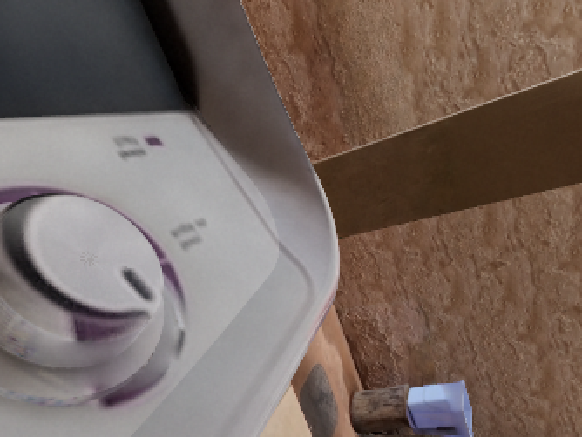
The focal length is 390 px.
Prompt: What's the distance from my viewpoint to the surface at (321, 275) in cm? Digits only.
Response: 19.6

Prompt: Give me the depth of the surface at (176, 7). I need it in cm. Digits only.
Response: 22.2

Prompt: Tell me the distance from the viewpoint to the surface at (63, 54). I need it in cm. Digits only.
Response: 16.4

